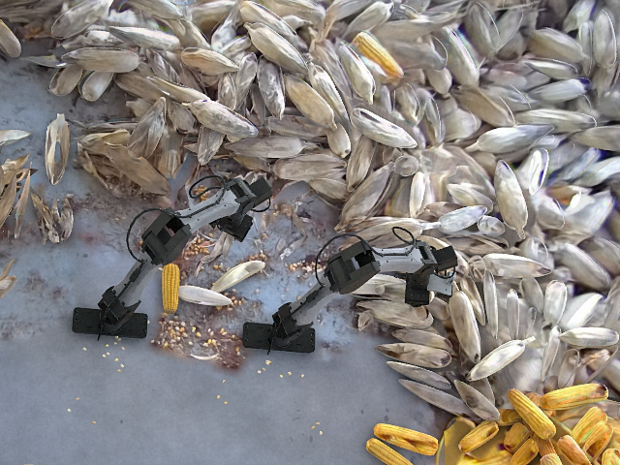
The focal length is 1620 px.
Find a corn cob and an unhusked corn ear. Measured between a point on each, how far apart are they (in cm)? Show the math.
Corn cob: at (417, 439), depth ≈ 434.4 cm
Unhusked corn ear: at (94, 55), depth ≈ 460.8 cm
Difference in the image plane ≈ 138.8 cm
Depth difference = 460.8 − 434.4 = 26.4 cm
Total distance = √(difference in the image plane² + depth difference²) = √(138.8² + 26.4²) = 141.3 cm
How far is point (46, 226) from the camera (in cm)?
444.3
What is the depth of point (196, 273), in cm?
434.6
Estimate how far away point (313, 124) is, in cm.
464.1
